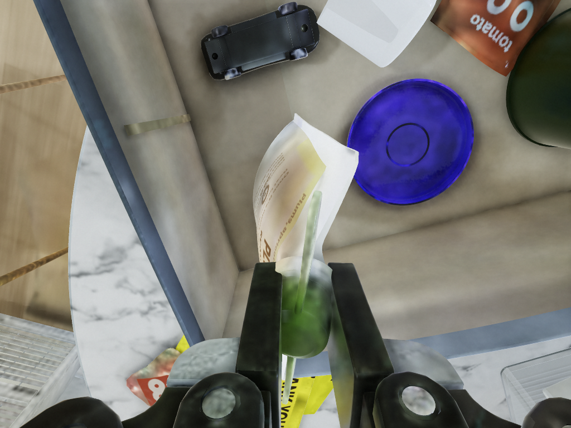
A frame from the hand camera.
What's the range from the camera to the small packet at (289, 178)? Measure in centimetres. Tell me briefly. Estimated at 11.2 centimetres.
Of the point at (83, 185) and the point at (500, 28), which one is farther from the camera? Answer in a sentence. The point at (83, 185) is farther.
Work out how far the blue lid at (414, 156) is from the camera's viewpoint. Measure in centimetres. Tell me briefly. 23.7 centimetres or so.
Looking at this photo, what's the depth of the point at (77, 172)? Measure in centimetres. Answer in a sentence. It's roughly 24.7 centimetres from the lens.
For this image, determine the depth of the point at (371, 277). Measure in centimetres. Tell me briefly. 22.1 centimetres or so.
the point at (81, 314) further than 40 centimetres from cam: no
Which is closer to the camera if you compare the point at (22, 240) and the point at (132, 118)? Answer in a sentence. The point at (132, 118) sits closer.
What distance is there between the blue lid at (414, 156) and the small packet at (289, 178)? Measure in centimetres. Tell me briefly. approx 15.7 centimetres
